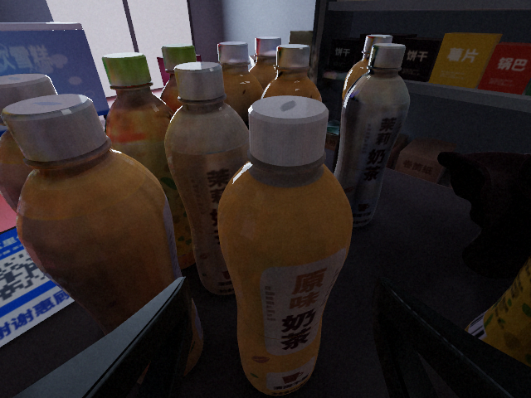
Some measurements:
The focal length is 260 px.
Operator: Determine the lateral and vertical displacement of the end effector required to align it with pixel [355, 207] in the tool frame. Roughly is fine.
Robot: right by 11 centimeters, down by 8 centimeters
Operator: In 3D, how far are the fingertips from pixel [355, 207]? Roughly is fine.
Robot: 26 centimeters
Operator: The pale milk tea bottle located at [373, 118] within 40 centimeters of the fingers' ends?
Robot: yes
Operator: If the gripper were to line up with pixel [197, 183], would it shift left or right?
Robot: left
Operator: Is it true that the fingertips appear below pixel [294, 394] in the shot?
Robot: no
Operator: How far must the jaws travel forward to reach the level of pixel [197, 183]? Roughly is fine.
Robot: 10 centimeters
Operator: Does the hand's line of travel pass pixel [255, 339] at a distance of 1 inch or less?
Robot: no
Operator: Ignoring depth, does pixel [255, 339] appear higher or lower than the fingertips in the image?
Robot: lower
